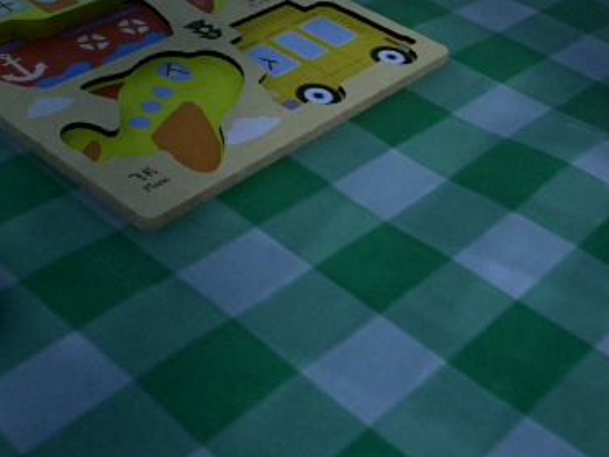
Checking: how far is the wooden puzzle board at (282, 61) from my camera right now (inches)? 16.1
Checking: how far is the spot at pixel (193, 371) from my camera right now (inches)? 10.8
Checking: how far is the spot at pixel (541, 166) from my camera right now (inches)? 14.8
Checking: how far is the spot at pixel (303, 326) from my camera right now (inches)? 11.7
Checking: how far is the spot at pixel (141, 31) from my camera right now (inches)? 16.1
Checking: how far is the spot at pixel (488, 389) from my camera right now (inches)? 11.5
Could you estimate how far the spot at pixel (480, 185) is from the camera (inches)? 14.4
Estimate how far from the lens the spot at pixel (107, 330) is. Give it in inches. 11.0
